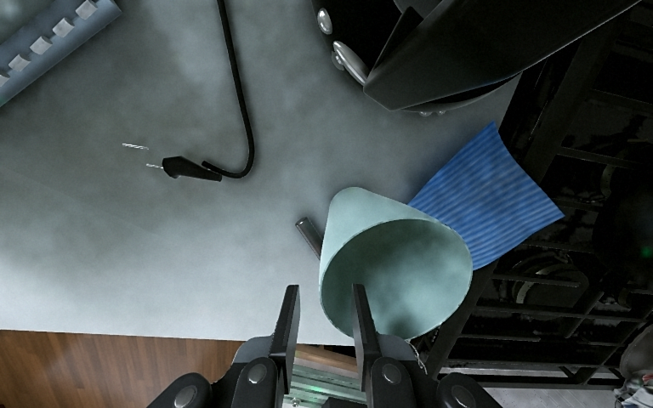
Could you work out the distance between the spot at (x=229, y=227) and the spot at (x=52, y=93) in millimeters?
190

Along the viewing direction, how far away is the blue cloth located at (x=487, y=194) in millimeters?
207

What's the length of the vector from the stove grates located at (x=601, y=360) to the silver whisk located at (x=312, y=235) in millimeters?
526

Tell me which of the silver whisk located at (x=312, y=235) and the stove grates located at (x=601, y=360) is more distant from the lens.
stove grates

